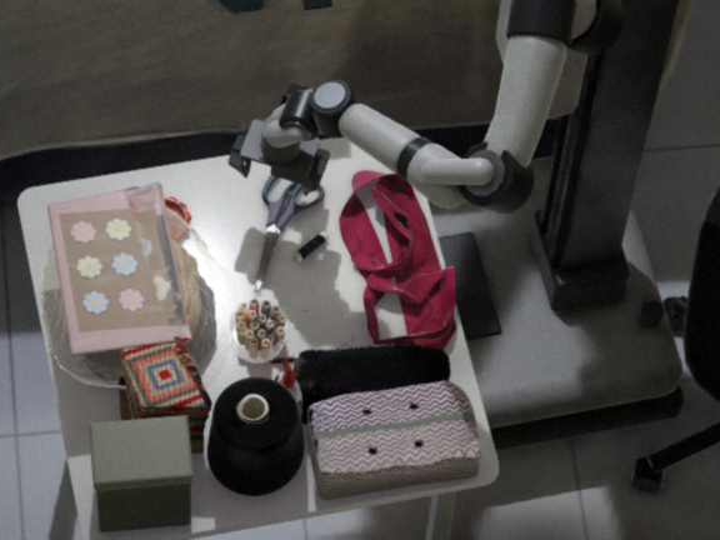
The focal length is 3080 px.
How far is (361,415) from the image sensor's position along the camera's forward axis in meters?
4.264

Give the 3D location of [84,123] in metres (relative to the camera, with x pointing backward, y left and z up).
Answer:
(-5.117, 0.458, 0.244)

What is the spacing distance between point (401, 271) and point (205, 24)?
24.33 inches

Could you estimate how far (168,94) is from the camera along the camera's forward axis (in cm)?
506.6

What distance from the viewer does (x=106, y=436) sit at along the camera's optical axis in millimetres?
4192

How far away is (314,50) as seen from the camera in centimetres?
498.3

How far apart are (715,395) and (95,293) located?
3.428 feet

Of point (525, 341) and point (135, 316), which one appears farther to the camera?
point (525, 341)

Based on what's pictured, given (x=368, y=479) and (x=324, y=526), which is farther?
(x=324, y=526)

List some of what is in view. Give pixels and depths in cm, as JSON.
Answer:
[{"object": "magenta fabric", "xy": [421, 314], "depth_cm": 449.2}, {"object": "olive storage box", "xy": [149, 500], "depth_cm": 422.3}, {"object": "purple zigzag pouch", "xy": [404, 445], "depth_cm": 424.7}, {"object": "pink flowered packet", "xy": [94, 271], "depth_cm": 435.4}, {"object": "lidded storage box", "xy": [151, 465], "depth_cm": 417.4}, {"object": "large black yarn cone", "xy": [244, 433], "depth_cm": 420.7}]

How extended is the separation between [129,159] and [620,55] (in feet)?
3.730

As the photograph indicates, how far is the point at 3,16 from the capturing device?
4799 mm

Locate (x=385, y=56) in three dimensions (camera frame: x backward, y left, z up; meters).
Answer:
(-5.022, -0.042, 0.348)

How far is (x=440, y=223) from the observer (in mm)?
5198

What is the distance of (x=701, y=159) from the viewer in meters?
5.525

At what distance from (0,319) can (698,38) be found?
1.388 meters

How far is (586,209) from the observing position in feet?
16.069

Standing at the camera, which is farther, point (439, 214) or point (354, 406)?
point (439, 214)
